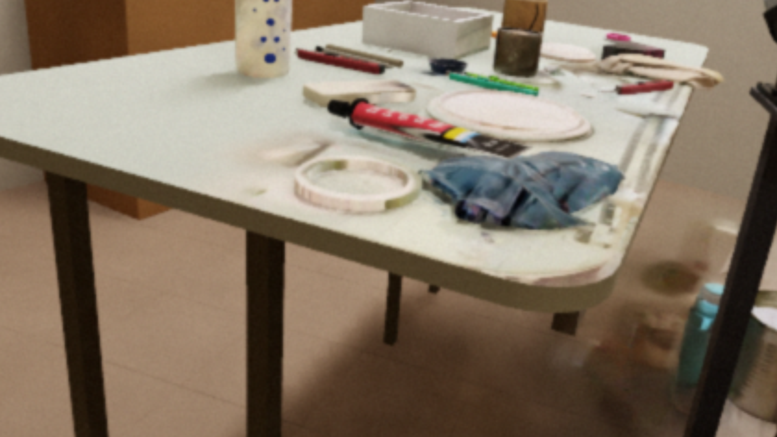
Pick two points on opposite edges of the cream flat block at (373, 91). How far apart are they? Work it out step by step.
Real size ≈ 12.5 cm
Opposite edges: (303, 95), (416, 90)
Apparent size = √((416 − 303)² + (95 − 90)²) = 113 px
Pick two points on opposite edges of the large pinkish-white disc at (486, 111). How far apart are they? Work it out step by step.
Real size ≈ 18.2 cm
Opposite edges: (425, 103), (589, 127)
Apparent size = √((589 − 425)² + (127 − 103)²) = 166 px
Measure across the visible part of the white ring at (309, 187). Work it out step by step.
Real size ≈ 9.2 cm
Opposite edges: (294, 183), (421, 183)
Apparent size = 421 − 294 = 127 px
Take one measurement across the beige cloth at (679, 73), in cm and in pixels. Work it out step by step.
Real size ≈ 19.9 cm
Opposite edges: (601, 60), (722, 81)
Apparent size = √((722 − 601)² + (81 − 60)²) = 123 px
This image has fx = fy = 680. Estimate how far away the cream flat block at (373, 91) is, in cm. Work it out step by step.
Depth = focal length × real size / apparent size = 680 × 12.5 / 113 = 75.2 cm
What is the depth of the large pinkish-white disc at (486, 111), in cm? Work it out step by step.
Depth = focal length × real size / apparent size = 680 × 18.2 / 166 = 74.6 cm
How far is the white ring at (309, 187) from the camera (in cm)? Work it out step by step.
Depth = focal length × real size / apparent size = 680 × 9.2 / 127 = 49.3 cm
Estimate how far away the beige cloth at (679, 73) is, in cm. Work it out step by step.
Depth = focal length × real size / apparent size = 680 × 19.9 / 123 = 110.0 cm
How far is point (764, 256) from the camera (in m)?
1.083
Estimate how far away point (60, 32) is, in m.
2.168
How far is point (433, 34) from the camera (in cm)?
104.2
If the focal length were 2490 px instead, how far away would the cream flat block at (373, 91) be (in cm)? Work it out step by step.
Depth = focal length × real size / apparent size = 2490 × 12.5 / 113 = 275.4 cm
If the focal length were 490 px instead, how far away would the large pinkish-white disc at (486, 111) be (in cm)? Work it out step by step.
Depth = focal length × real size / apparent size = 490 × 18.2 / 166 = 53.7 cm
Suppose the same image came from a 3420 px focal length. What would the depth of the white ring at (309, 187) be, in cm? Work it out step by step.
Depth = focal length × real size / apparent size = 3420 × 9.2 / 127 = 247.7 cm
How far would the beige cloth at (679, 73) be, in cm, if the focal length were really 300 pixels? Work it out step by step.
Depth = focal length × real size / apparent size = 300 × 19.9 / 123 = 48.5 cm
